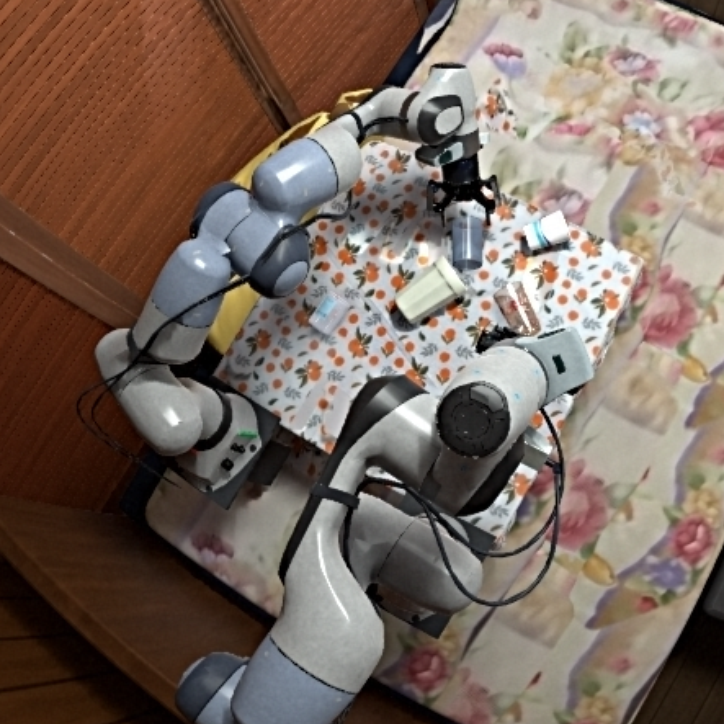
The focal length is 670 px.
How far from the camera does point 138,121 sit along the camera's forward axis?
1486mm

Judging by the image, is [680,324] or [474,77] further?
[474,77]

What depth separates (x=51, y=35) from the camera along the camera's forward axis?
1.153 meters

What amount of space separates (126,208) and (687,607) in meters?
1.643

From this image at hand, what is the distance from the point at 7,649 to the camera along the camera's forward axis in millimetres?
1299

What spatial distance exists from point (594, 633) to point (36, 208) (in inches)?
61.27

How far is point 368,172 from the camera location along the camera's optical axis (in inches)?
59.91

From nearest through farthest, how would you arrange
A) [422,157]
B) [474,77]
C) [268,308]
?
[422,157]
[268,308]
[474,77]

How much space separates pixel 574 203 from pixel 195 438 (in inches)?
44.37

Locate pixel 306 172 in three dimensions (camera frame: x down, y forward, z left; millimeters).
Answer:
(-277, 959, 84)

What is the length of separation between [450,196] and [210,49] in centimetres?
76.3

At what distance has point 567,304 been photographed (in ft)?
4.343

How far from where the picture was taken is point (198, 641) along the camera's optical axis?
4.304ft

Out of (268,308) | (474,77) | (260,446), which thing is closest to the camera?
(260,446)

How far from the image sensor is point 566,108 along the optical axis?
172.3 centimetres

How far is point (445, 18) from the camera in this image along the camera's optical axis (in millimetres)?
1934

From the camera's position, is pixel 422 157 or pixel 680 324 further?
pixel 680 324

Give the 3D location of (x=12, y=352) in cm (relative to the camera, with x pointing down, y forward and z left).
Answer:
(1.1, 150.0, 85.1)

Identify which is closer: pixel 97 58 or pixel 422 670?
pixel 97 58

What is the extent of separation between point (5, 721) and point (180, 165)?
4.571 feet

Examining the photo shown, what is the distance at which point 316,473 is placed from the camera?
1.633 meters

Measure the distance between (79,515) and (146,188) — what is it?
85.5cm

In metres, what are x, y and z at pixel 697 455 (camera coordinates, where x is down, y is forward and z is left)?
(0.242, 1.410, -0.755)
